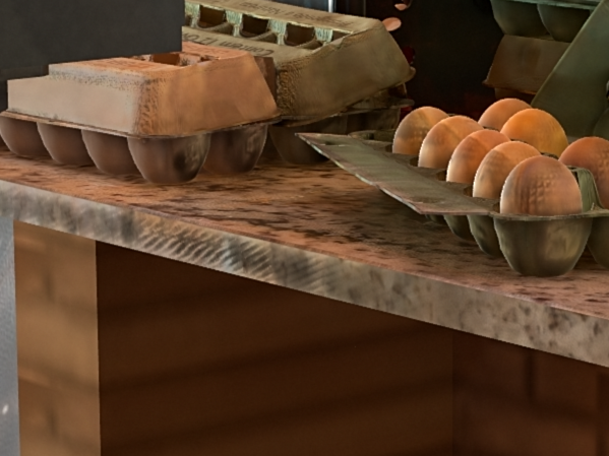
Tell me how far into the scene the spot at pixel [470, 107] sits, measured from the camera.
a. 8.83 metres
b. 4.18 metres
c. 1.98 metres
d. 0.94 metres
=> c.
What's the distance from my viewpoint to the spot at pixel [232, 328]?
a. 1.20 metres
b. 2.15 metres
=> b.
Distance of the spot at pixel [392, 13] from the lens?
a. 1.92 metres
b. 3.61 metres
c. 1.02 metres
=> a.
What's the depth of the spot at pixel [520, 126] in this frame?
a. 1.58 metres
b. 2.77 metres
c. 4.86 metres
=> a.
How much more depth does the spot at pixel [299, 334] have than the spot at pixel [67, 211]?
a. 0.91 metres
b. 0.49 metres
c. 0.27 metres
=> b.
